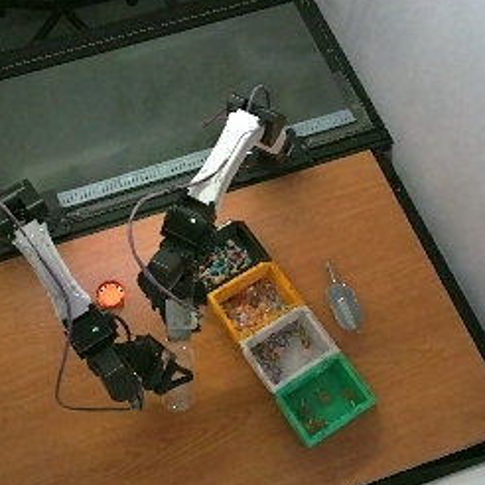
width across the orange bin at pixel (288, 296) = 12 centimetres.
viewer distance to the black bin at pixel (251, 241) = 137 centimetres.
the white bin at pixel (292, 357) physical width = 12 centimetres.
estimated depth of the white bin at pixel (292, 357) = 131 centimetres.
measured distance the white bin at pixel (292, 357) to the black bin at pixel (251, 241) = 27 centimetres.
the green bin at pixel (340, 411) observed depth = 126 centimetres.
